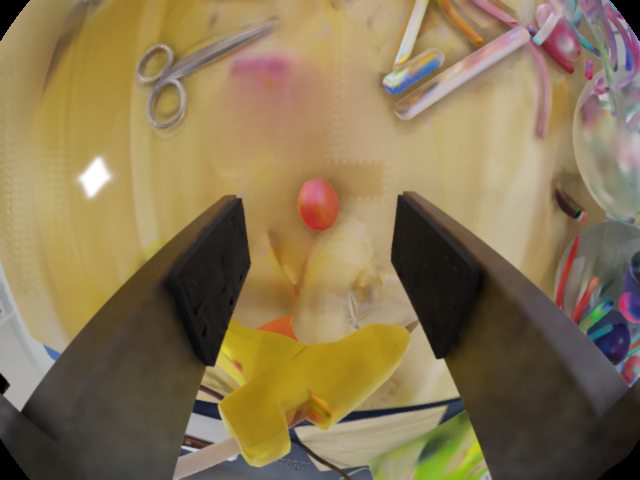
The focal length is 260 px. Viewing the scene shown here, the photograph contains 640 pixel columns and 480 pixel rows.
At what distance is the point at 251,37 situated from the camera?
105 mm

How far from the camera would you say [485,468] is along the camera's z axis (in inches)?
6.12

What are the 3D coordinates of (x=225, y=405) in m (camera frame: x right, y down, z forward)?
(-0.034, 0.060, 0.076)

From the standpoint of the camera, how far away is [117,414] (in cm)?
1.9

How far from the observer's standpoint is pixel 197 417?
202 millimetres

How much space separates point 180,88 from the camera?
111 millimetres

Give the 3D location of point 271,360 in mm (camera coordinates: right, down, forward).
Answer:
(-21, 52, 102)

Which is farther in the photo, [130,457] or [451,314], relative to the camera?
[451,314]

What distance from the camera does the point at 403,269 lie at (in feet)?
0.234

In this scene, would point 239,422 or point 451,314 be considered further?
point 239,422

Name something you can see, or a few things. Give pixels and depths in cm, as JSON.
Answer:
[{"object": "small steel scissors", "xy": [234, 43], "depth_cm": 10.5}, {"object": "short glossy rod", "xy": [395, 83], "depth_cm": 10.8}, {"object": "yellow glue gun", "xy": [358, 362], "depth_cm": 10.6}, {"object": "beige paper sheet", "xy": [367, 435], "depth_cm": 22.1}]

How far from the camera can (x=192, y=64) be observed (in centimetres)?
10.8

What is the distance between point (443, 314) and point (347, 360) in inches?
2.84

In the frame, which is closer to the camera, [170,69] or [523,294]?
[523,294]

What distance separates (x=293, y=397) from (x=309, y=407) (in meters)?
0.010

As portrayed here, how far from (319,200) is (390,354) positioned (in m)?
0.084

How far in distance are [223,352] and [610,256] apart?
24.1cm

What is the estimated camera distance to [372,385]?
0.334ft
